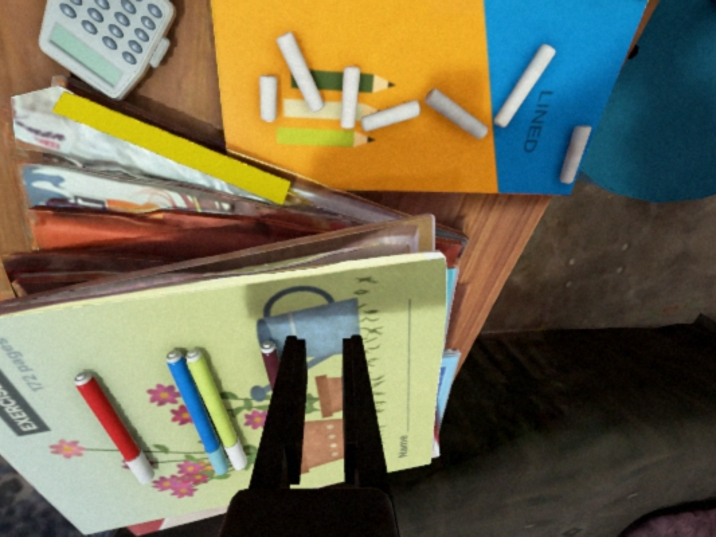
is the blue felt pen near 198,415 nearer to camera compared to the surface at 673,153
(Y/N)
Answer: Y
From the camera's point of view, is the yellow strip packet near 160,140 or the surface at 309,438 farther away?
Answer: The surface at 309,438
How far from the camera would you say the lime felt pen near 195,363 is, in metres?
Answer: Roughly 0.161 metres
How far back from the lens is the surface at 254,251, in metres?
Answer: Roughly 0.177 metres
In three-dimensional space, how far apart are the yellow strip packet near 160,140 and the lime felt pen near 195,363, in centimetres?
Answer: Roughly 11.7 centimetres
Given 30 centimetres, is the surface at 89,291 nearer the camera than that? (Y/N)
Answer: Y
